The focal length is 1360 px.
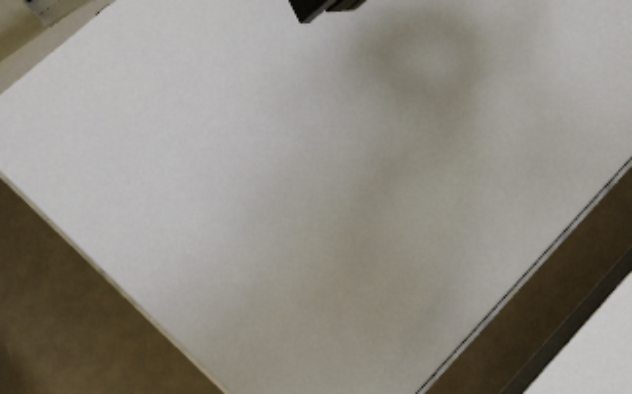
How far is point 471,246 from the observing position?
62.5 cm

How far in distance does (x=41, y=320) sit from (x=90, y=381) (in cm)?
8.0

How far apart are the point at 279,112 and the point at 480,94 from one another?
96 mm

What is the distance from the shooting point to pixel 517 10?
2.173 ft

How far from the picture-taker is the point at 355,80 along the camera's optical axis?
0.65 m

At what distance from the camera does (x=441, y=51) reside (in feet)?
2.15

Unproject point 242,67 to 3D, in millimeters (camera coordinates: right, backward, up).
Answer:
(-35, -657, 63)

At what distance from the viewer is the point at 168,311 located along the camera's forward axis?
0.62 meters

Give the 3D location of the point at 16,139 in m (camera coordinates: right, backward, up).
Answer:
(-0.144, -0.648, 0.028)

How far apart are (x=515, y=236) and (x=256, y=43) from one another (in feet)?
0.51

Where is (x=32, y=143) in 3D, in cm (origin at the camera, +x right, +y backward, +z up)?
(-13.6, -64.7, 2.6)

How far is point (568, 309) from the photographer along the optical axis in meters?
1.34

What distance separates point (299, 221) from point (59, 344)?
76.5 cm

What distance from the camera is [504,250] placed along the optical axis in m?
0.62

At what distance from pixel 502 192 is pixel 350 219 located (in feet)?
0.23

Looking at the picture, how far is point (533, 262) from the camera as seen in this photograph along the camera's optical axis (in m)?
0.62

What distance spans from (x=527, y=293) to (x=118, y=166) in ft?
2.54

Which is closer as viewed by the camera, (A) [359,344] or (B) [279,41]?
(A) [359,344]

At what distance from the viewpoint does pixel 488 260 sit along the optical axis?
622 mm
